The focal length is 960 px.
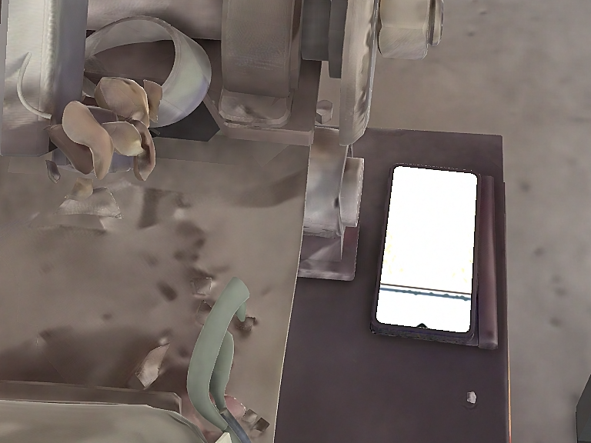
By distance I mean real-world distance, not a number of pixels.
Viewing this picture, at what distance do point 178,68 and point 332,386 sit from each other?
0.319 meters

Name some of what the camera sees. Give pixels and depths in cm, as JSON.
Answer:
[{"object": "mobile phone", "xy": [432, 205], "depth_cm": 77.0}]

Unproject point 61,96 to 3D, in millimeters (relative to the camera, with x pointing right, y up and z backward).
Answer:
(-87, 47, -357)

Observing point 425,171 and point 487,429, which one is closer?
point 487,429

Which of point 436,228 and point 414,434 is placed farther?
point 436,228

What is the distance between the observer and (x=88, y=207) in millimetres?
490

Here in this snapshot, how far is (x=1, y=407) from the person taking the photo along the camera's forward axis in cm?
34.4

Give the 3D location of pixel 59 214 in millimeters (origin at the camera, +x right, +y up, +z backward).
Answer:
(-121, 4, -492)

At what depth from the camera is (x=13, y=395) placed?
0.477m

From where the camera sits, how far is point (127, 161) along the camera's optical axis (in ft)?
1.524

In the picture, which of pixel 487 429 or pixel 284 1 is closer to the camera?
pixel 284 1

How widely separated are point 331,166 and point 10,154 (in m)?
0.326

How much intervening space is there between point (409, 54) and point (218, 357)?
17.9cm

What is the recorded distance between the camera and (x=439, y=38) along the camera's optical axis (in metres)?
0.456

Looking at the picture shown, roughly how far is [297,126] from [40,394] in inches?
7.23

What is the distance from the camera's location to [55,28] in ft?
1.137

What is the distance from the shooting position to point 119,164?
0.451 m

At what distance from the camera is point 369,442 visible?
65.3 centimetres
